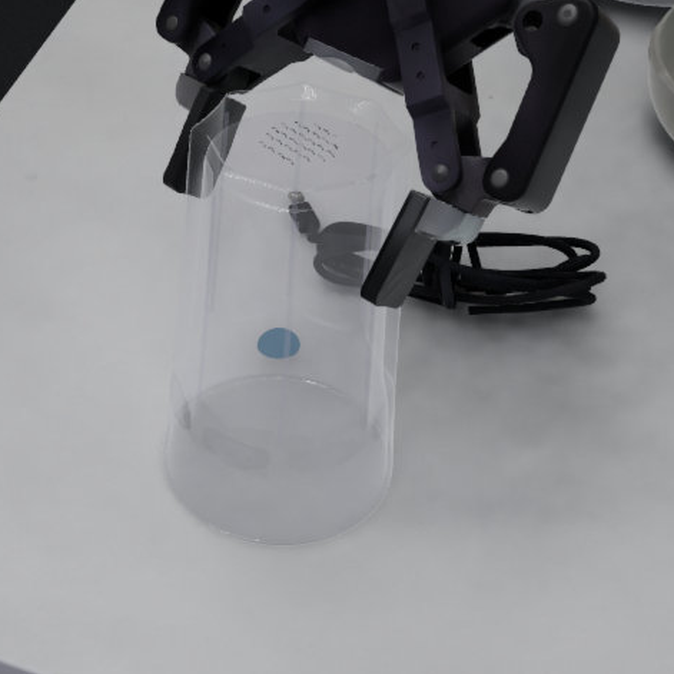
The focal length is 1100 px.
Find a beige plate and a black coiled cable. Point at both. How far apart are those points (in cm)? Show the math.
Beige plate: at (673, 109), depth ≈ 58.7 cm
Black coiled cable: at (435, 282), depth ≈ 50.2 cm
Offset in the image plane ≈ 17.6 cm
Depth offset = 58.7 - 50.2 = 8.5 cm
Distance = √(offset in the image plane² + depth offset²) = √(17.6² + 8.5²) = 19.5 cm
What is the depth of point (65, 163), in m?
0.596
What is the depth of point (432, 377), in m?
0.484
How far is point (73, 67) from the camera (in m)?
0.671
